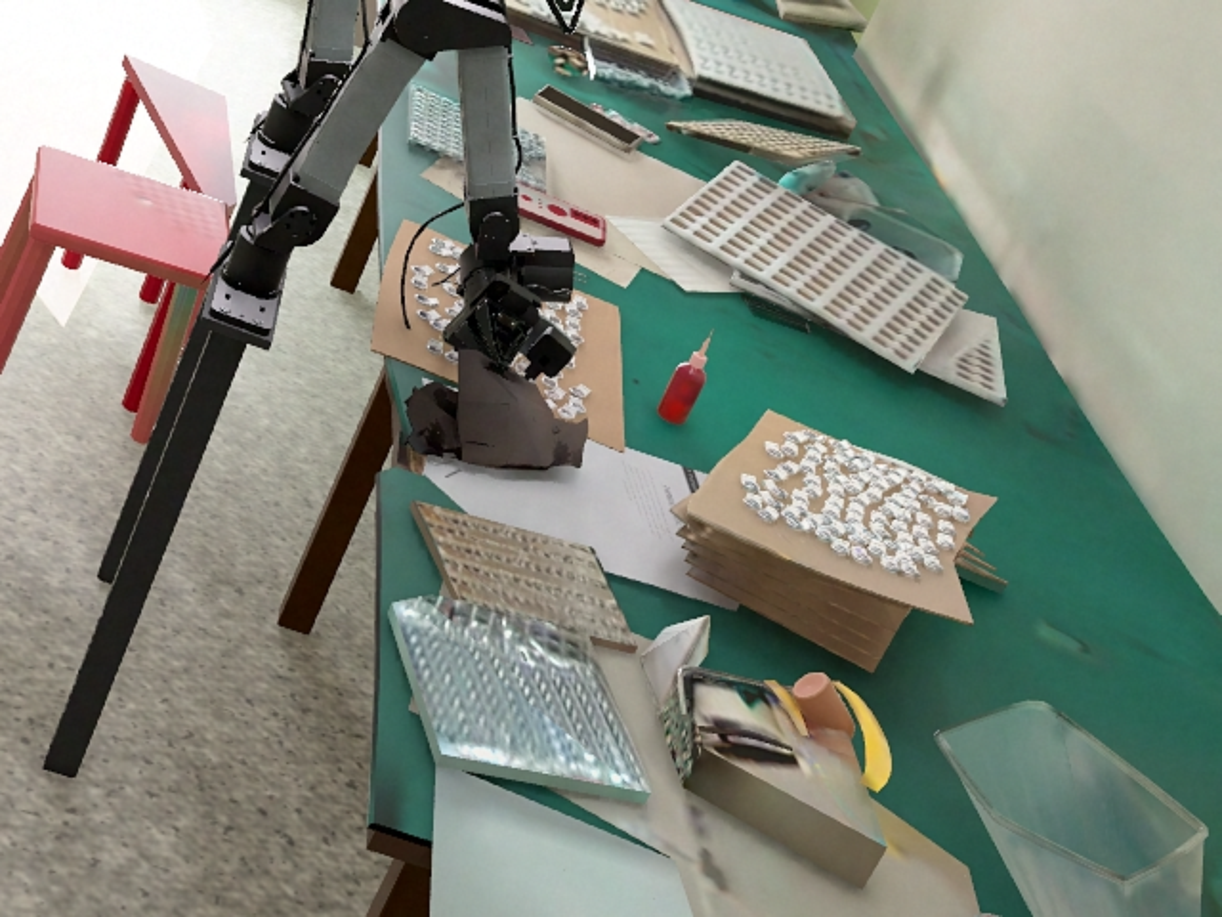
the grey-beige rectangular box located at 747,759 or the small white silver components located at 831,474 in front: grey-beige rectangular box
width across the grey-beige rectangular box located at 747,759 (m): 0.20
